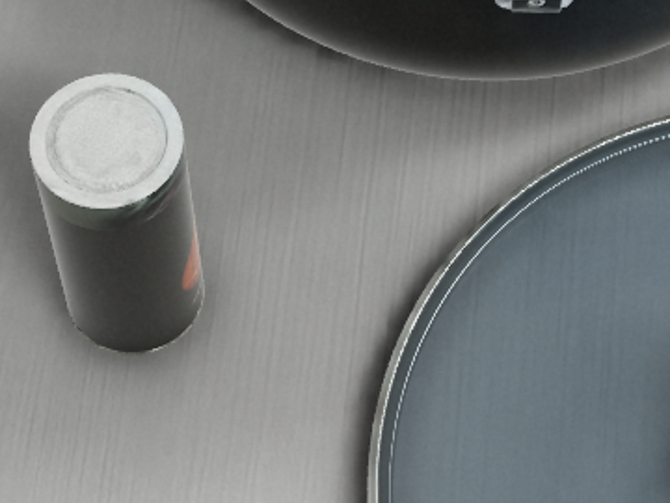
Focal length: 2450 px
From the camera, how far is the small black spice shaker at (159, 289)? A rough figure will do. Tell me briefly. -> About 68 centimetres from the camera.
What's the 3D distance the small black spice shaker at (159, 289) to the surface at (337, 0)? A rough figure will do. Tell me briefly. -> They're about 10 centimetres apart.
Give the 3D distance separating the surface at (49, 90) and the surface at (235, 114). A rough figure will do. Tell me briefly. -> About 6 centimetres apart.
